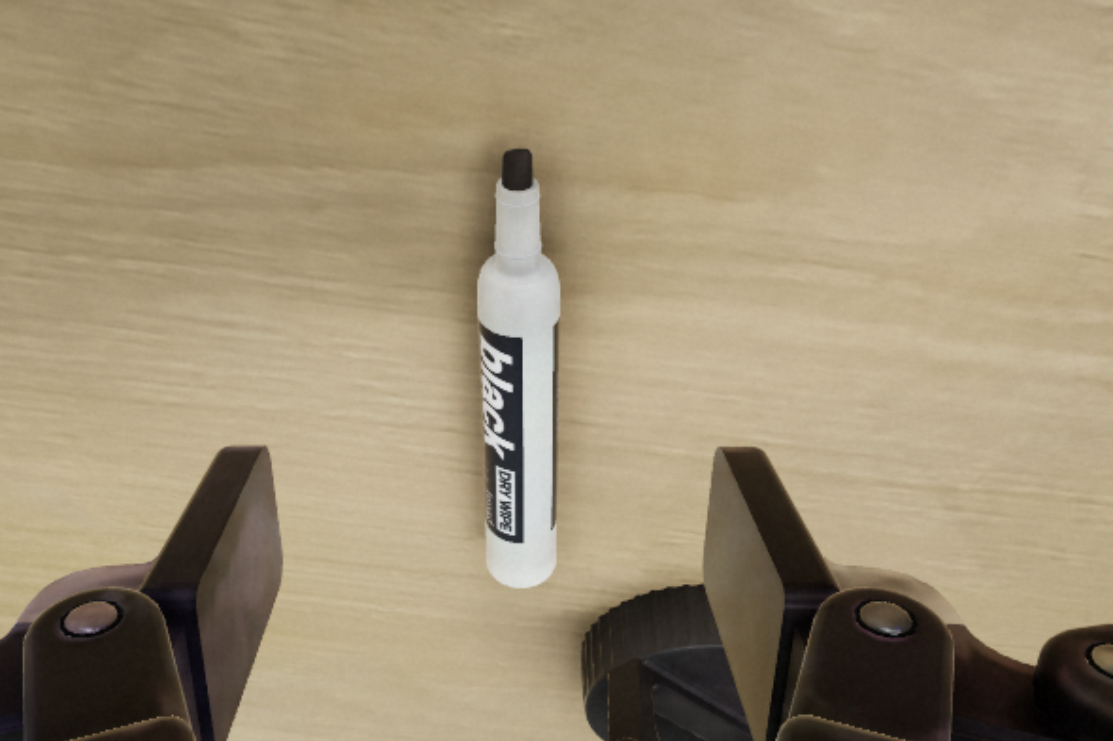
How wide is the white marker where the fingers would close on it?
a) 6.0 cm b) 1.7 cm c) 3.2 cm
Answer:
b
